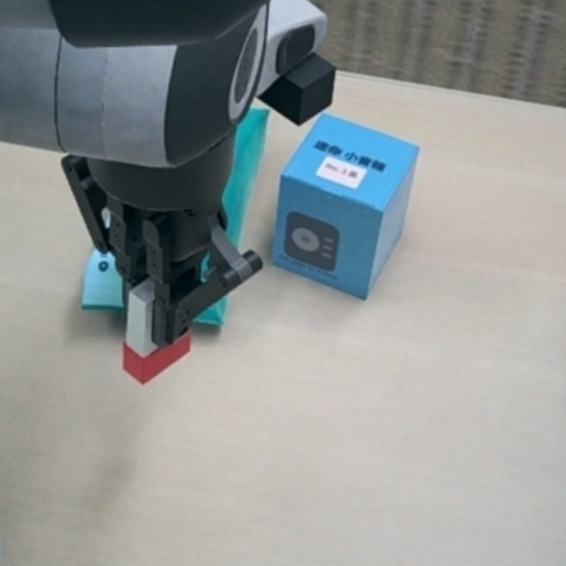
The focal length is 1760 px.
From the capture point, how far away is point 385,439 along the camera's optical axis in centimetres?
107.7

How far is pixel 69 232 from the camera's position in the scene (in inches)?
46.38

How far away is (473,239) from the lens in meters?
1.202

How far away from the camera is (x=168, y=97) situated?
68.8 centimetres

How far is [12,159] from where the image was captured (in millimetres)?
1222

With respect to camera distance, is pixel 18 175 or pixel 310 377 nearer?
pixel 310 377

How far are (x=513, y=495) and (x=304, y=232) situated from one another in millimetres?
219

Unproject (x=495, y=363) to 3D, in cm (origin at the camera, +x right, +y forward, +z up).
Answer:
(13.6, 112.6, -5.2)

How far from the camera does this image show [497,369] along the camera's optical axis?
3.684 feet

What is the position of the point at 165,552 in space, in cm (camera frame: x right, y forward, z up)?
(-6.8, 100.8, -15.5)

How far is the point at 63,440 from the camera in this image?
41.66 inches

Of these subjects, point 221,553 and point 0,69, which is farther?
point 221,553

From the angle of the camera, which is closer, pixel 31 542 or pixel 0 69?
pixel 0 69

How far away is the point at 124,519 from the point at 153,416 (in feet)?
0.259

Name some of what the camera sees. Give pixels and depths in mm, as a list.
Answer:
- small blue box [325,222]: 1123 mm

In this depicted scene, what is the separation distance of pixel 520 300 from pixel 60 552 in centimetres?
35.8

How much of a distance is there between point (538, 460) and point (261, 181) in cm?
29.0

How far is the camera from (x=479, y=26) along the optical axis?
196.3 cm
